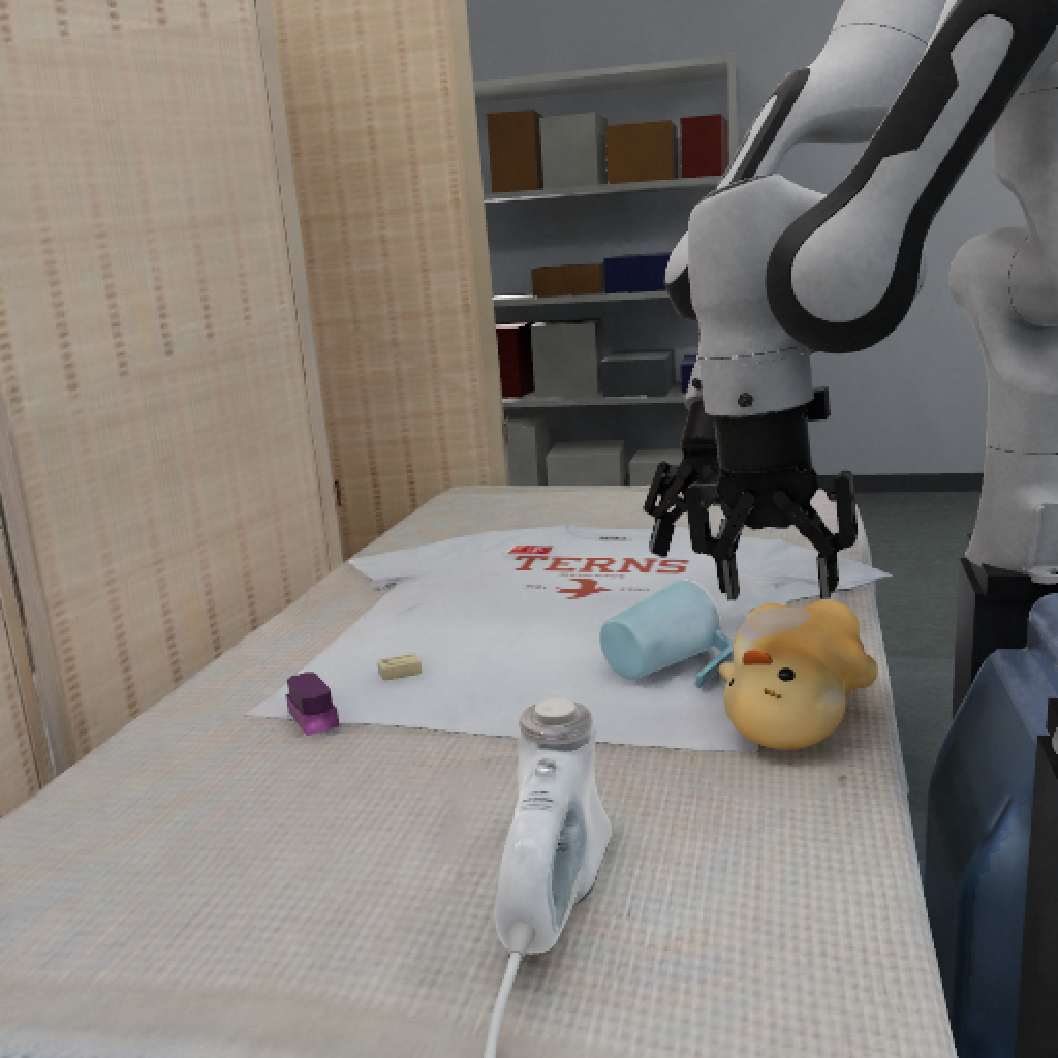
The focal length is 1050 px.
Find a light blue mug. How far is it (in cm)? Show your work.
Location: (668, 620)
Edges: (617, 674), (718, 615)
Span in the image = √((718 - 617)² + (674 - 615)²) = 117 px
Real span ≈ 11.9 cm
Depth = focal length × real span / span in the image = 1050 × 11.9 / 117 = 106.8 cm
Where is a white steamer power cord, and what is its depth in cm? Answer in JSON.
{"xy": [496, 1021], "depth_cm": 55.7}
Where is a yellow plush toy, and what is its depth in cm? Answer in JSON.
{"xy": [790, 678], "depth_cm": 86.1}
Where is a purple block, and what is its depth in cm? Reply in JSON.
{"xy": [313, 705], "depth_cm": 96.5}
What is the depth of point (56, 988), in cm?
65.3
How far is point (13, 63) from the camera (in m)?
1.078
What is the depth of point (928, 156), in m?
0.668
